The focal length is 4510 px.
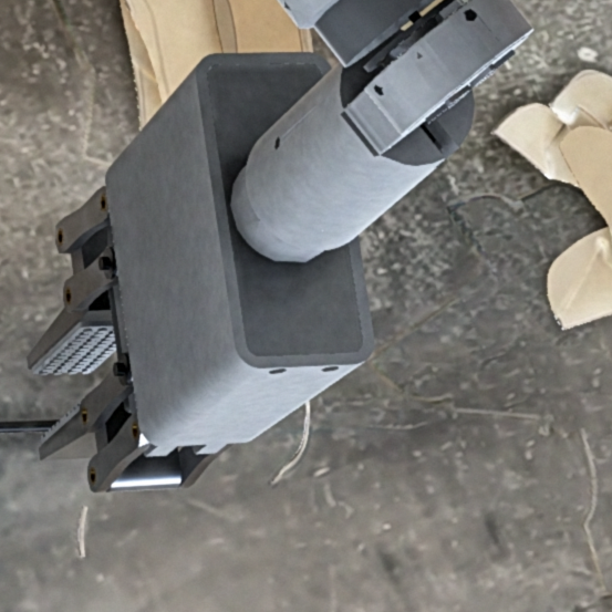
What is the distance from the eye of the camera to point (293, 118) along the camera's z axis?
127.5 cm

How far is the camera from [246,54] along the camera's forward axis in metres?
1.34

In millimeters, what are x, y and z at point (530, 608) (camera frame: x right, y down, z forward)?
(79, 106, 1586)

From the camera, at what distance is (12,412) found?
153.8cm

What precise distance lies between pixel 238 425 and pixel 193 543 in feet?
0.56

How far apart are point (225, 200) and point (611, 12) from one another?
37.7 cm

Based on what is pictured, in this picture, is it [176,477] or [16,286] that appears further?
[16,286]

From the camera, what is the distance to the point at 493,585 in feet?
5.19

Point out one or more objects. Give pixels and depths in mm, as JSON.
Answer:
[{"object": "light tan strip", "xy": [153, 100], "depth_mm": 1588}, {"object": "dark steel nail", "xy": [8, 426], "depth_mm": 1530}]

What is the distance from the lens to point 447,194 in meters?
1.62

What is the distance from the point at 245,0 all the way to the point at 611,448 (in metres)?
0.21

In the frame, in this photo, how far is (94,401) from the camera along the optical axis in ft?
4.74

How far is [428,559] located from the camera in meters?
1.58

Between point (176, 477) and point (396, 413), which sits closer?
point (176, 477)

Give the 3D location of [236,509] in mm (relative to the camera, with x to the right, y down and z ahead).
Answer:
(-24, 70, 1557)

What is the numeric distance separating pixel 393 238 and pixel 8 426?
0.17 m

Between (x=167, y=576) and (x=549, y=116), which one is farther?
(x=549, y=116)

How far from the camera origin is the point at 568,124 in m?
1.64
